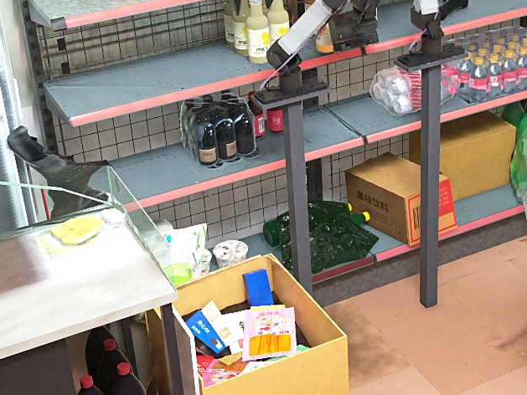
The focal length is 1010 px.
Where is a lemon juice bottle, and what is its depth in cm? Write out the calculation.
Location: (255, 38)
Opposite edges: (255, 2), (260, 63)
Span in the image = sqrt((260 - 255)^2 + (63 - 2)^2) = 61 px
Real span: about 18.2 cm
Distance = focal length * real span / span in the image = 1010 * 18.2 / 61 = 301.3 cm
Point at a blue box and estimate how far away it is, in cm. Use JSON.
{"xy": [263, 297], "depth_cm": 295.1}
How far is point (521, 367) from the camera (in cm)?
309.4
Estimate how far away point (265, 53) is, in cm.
296.9
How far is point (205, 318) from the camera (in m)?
2.893
